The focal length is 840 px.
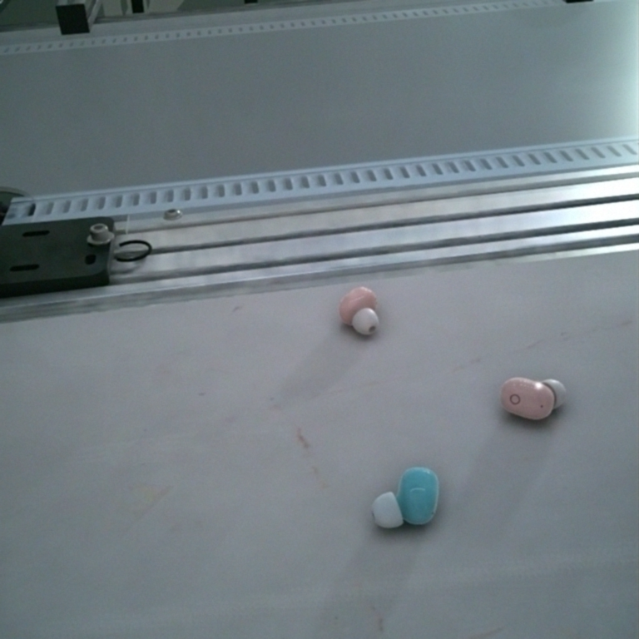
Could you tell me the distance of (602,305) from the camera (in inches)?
16.18

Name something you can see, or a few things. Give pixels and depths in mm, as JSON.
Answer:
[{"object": "pink earbud", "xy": [522, 399], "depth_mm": 336}, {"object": "blue earbud", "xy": [425, 486], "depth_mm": 295}]

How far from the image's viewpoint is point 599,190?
517 mm

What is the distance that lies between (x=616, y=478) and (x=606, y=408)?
0.136ft

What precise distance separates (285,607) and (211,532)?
1.72 inches

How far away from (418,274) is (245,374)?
126 mm

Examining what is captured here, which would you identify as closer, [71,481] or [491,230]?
[71,481]

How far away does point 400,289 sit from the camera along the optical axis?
43.4 centimetres

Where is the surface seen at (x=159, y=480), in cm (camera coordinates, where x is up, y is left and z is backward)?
(-6.3, 6.3, -32.6)

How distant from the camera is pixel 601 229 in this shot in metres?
0.489

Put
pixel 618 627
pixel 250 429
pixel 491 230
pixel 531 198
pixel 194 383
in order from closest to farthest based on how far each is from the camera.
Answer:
pixel 618 627
pixel 250 429
pixel 194 383
pixel 491 230
pixel 531 198

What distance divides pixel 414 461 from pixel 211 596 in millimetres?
95

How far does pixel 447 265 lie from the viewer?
462 millimetres

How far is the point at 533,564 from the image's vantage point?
0.928 ft

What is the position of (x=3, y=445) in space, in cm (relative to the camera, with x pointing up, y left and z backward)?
(-5.3, 13.2, -34.9)

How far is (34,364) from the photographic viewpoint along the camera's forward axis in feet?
1.298

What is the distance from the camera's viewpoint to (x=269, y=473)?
0.326 metres

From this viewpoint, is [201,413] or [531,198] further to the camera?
[531,198]
